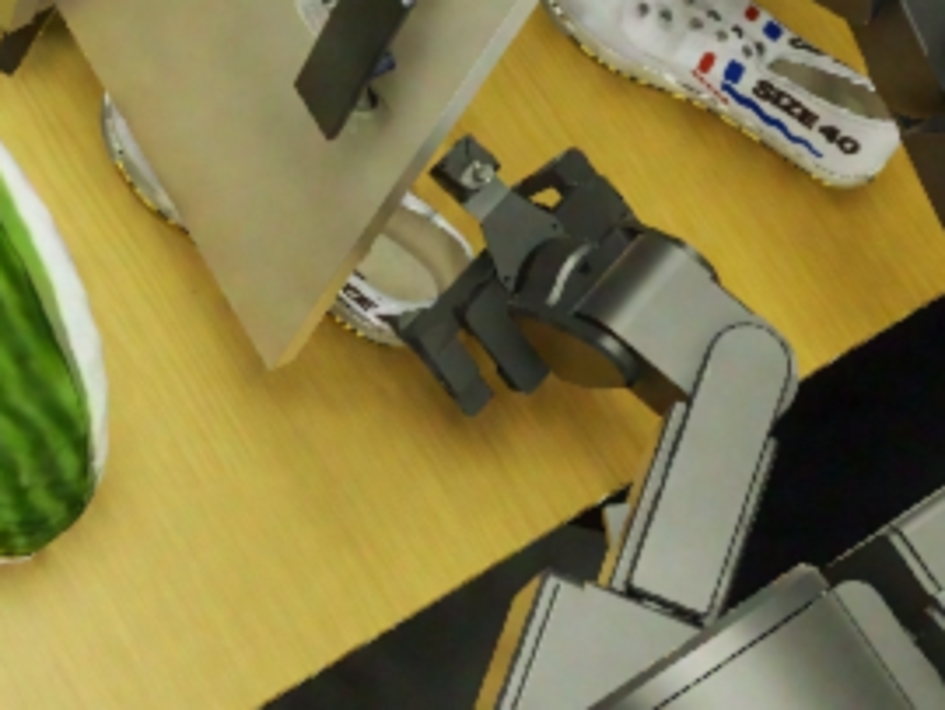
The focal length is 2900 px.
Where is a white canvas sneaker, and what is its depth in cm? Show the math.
Location: (677, 40)
Edge pixels: (698, 108), (759, 6)
Size in the image = √((759 − 698)² + (108 − 6)²) = 119 px
Real size ≈ 7.4 cm
Depth = focal length × real size / size in the image = 2900 × 7.4 / 119 = 180.3 cm
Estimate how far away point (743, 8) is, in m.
1.816
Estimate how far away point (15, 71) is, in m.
1.741
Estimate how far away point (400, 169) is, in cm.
129.1
